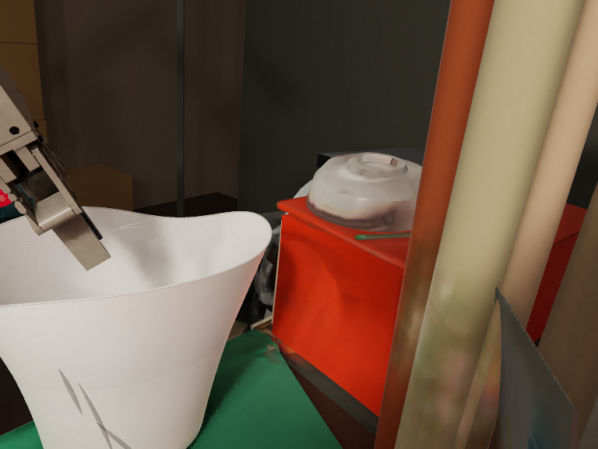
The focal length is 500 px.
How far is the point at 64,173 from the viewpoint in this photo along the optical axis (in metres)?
0.377

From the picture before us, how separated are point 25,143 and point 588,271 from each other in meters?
0.378

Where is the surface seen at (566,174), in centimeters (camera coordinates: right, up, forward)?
(18.6, 3.5, 35.0)

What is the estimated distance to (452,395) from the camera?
1.404 feet

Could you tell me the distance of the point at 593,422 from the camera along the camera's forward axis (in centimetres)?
35.1

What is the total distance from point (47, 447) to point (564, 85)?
0.533 metres

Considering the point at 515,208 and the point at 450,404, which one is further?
the point at 450,404

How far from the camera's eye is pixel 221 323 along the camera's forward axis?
1.446ft

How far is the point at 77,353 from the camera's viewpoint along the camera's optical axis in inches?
14.79

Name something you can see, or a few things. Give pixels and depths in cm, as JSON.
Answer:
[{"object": "thin green stick", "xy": [387, 235], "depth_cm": 60.2}, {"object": "long beige cylinder", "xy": [547, 206], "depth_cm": 35.7}]

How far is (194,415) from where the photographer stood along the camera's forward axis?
0.497 metres

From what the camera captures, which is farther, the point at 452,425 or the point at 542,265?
the point at 452,425

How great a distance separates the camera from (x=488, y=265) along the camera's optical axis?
0.391 metres

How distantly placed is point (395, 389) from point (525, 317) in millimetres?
166

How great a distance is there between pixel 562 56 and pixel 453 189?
12.0 cm

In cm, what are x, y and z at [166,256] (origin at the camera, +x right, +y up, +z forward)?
(-15.9, -3.9, 60.4)

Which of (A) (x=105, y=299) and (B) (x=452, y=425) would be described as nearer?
(A) (x=105, y=299)

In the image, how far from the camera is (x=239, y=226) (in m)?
0.558
